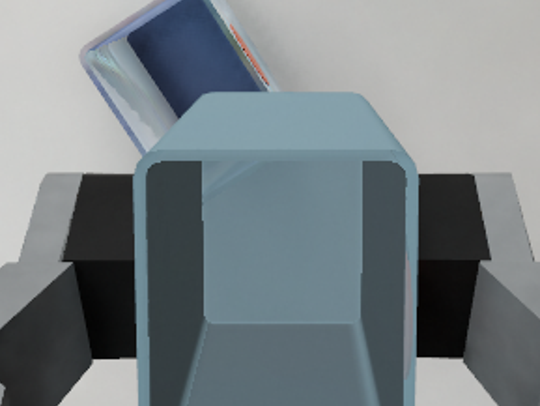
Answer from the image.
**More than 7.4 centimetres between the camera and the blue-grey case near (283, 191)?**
Yes.

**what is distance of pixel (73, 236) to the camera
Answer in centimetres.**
11.9 centimetres.

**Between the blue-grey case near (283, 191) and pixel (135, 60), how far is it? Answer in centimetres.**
10.9 centimetres.

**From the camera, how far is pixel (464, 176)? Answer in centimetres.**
12.6 centimetres.

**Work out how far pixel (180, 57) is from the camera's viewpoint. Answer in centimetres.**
27.7 centimetres.

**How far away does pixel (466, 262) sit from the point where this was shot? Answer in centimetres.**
11.6 centimetres.

